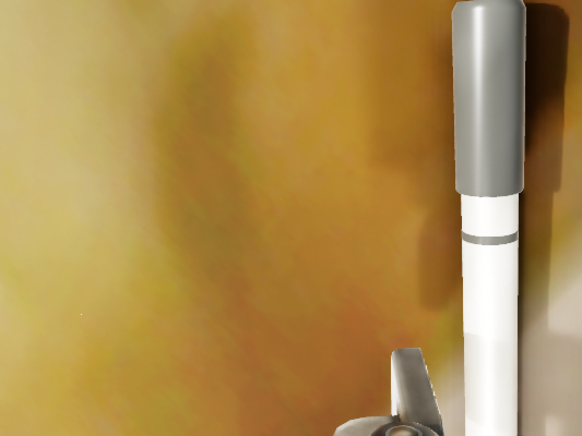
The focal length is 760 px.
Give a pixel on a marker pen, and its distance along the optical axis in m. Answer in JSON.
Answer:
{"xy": [489, 388], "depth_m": 0.174}

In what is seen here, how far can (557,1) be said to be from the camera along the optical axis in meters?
0.165

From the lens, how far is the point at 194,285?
18.9 centimetres

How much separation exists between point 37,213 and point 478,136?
108mm

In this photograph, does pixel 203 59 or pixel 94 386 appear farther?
pixel 94 386

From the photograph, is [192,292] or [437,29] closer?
[437,29]

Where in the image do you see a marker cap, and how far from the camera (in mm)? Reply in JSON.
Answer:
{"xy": [491, 121], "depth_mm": 157}

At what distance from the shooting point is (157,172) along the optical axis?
183 millimetres

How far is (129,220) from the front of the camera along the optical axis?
0.187m

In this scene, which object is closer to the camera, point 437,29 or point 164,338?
point 437,29

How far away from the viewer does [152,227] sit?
7.35 inches

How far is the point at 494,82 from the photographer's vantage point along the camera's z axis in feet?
0.508

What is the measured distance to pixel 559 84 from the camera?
0.169 metres

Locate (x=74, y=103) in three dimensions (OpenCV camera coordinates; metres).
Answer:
(-0.051, -0.027, 0.181)

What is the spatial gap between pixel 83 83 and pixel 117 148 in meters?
0.017

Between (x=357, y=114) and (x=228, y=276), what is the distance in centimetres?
5.1

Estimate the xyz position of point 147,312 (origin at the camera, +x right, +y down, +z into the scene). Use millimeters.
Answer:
(-36, 24, 192)

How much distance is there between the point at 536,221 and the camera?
177 millimetres
